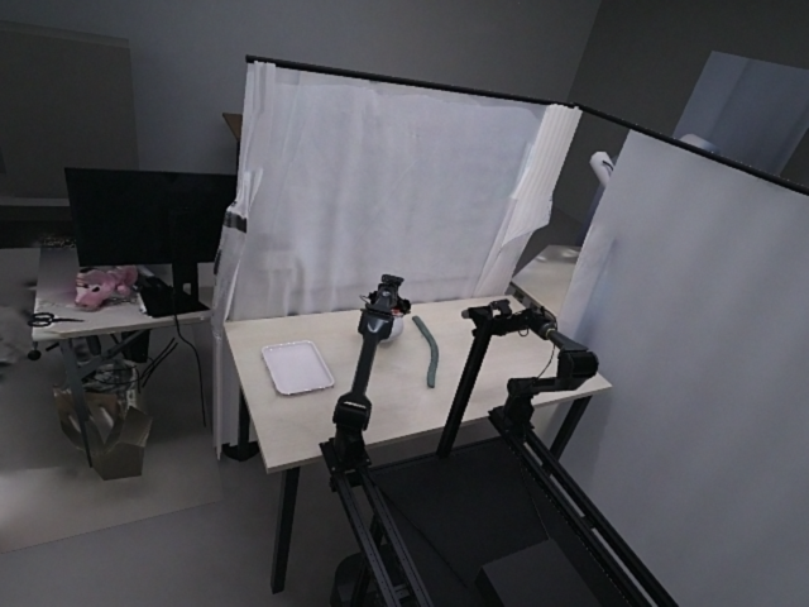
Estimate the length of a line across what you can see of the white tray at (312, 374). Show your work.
Actual size ≈ 20.0 cm
Edge pixels: (269, 371), (324, 361)
Apparent size = √((324 - 269)² + (371 - 361)²) = 56 px
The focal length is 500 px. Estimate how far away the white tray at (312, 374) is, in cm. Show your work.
Depth = focal length × actual size / apparent size = 500 × 20.0 / 56 = 178.6 cm
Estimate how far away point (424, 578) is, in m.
1.206
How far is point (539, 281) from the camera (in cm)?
276.9
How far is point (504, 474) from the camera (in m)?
1.533
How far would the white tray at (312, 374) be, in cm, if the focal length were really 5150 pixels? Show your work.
Depth = focal length × actual size / apparent size = 5150 × 20.0 / 56 = 1839.3 cm
